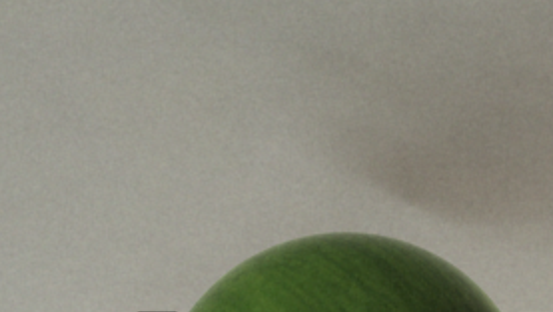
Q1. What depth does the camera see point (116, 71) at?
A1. 14.5cm

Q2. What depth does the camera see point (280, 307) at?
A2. 9.9cm

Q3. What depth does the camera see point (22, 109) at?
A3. 15.5cm

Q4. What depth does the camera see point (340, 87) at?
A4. 14.3cm

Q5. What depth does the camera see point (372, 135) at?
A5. 15.2cm

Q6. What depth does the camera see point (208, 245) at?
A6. 18.7cm

